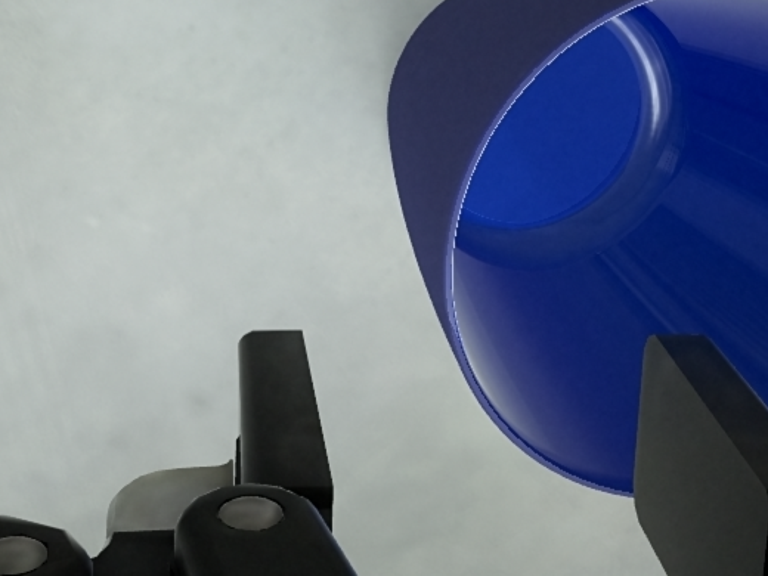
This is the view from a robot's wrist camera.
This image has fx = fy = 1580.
Query: how far r the fingers from the blue cup at pixel [687, 160]
Give it in cm. Format: JSON
Result: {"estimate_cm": 12.9}
Query: What is the distance that the fingertips are from the spot at [411, 482], in cm? Format: JSON
Result: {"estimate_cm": 14.7}
